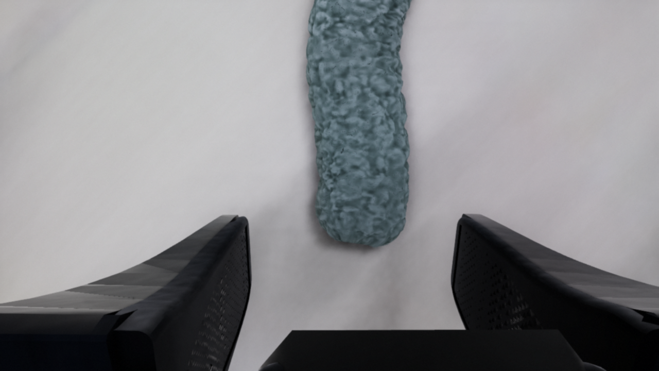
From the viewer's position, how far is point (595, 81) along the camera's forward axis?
16.9cm

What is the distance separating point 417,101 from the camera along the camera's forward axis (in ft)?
0.554

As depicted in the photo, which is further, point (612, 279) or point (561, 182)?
point (561, 182)

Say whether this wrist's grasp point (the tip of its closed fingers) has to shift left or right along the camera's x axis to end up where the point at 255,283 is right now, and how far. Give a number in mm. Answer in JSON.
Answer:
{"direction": "left", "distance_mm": 33}

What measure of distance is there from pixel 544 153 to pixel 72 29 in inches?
7.03

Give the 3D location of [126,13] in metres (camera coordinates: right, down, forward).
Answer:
(-0.074, -0.063, 0.169)

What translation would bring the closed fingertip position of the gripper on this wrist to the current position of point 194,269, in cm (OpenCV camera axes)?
(-3.0, -0.1, -4.1)

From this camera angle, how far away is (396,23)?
0.154 meters

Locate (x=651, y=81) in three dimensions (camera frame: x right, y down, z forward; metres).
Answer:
(0.117, -0.038, 0.169)

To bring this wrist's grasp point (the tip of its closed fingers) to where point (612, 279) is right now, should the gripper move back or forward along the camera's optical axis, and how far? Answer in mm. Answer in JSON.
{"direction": "back", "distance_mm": 49}

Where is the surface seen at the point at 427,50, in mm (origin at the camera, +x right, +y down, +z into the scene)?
(36, -49, 169)

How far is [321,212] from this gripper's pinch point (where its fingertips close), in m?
0.030

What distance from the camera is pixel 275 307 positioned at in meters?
0.169

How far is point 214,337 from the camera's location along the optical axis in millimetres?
90

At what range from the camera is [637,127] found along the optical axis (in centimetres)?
16.9

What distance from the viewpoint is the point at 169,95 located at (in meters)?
0.169

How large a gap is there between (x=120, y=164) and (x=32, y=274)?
0.170 ft

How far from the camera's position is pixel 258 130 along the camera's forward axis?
16.9 centimetres

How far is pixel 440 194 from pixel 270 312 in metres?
0.076

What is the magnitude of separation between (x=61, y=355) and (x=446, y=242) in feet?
0.454

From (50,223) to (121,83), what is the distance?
5.8 centimetres

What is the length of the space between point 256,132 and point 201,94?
25 millimetres

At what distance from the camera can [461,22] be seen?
16.9 centimetres

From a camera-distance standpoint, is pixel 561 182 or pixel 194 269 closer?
pixel 194 269
